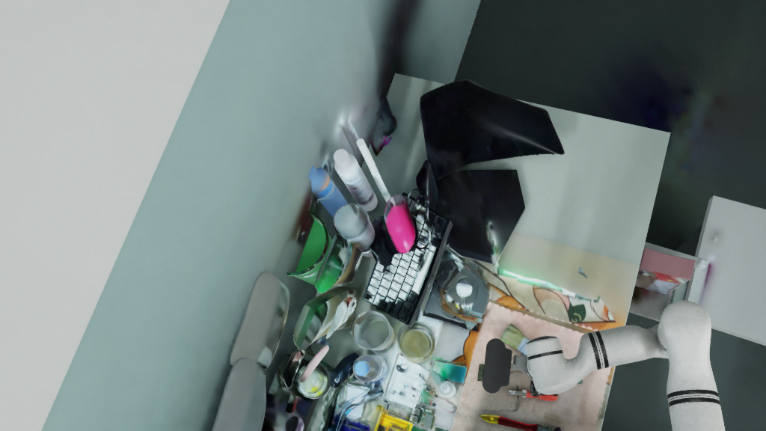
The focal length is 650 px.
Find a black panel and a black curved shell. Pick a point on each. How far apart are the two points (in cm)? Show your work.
Black panel: at (499, 198), depth ~ 158.3 cm
Black curved shell: at (470, 121), depth ~ 153.8 cm
Offset across the image ~ 19.6 cm
Depth offset = 158.3 - 153.8 = 4.5 cm
Straight-line distance = sqrt(offset across the image**2 + depth offset**2) = sqrt(19.6**2 + 4.5**2) = 20.1 cm
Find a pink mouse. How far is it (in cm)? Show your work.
Pixel: (394, 236)
Edges: (386, 202), (413, 251)
Size in the image = sqrt((413 - 386)**2 + (251 - 202)**2) = 56 px
Real size ~ 13.0 cm
Depth = focal length * real size / size in the image = 650 * 13.0 / 56 = 150.9 cm
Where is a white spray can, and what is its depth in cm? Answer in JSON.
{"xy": [360, 192], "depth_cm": 152.2}
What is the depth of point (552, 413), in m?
1.437
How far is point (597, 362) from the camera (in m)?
1.015
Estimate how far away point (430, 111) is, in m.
1.555
